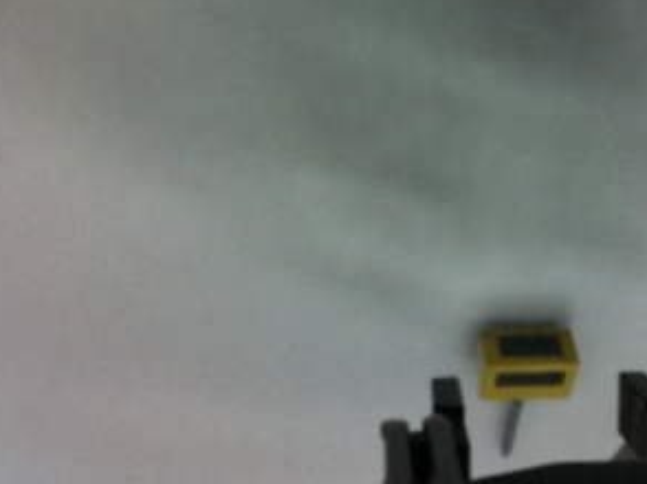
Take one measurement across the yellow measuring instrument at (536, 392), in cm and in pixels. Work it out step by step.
Actual size ≈ 3.0 cm
Endpoints: (479, 394), (571, 391)
Size in the image = sqrt((571 - 479)^2 + (394 - 391)^2) = 92 px
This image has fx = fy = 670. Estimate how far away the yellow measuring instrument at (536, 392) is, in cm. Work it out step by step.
Distance = focal length * actual size / size in the image = 670 * 3.0 / 92 = 21.8 cm
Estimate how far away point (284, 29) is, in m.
0.16
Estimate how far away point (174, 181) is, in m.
0.18
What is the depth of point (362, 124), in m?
0.18
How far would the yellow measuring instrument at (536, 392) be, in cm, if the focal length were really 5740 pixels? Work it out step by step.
Distance = focal length * actual size / size in the image = 5740 * 3.0 / 92 = 187.2 cm
